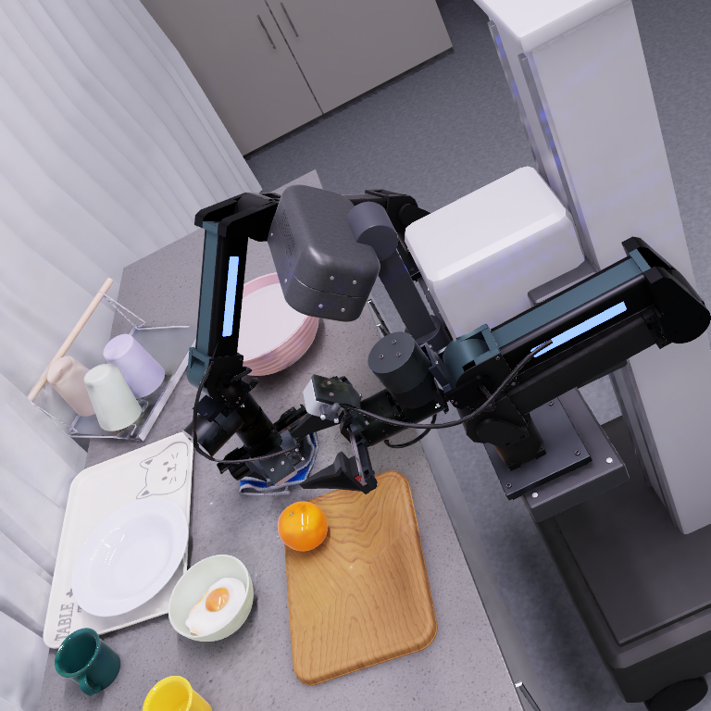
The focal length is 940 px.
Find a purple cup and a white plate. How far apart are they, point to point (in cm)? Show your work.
Purple cup: pixel (143, 366), depth ≈ 181.9 cm
White plate: pixel (122, 556), depth ≈ 161.7 cm
Gap in the image plane ≈ 32.7 cm
Depth gap = 181.9 - 161.7 = 20.2 cm
Straight-line distance = sqrt(gap in the image plane^2 + depth gap^2) = sqrt(32.7^2 + 20.2^2) = 38.4 cm
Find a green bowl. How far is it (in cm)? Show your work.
Location: (186, 593)
Opposite edges: (179, 633), (245, 567)
Size in the image = sqrt((245 - 179)^2 + (633 - 567)^2) = 93 px
Physical size ≈ 13.6 cm
Depth = focal length * physical size / size in the image = 940 * 13.6 / 93 = 137.5 cm
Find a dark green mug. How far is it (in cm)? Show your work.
Location: (81, 666)
Opposite edges: (64, 639), (109, 684)
Size in the image = sqrt((109 - 64)^2 + (684 - 639)^2) = 64 px
Physical size ≈ 9.9 cm
Depth = focal length * physical size / size in the image = 940 * 9.9 / 64 = 145.4 cm
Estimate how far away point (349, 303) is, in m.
1.242
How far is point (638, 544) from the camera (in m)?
1.805
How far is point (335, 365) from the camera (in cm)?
173.7
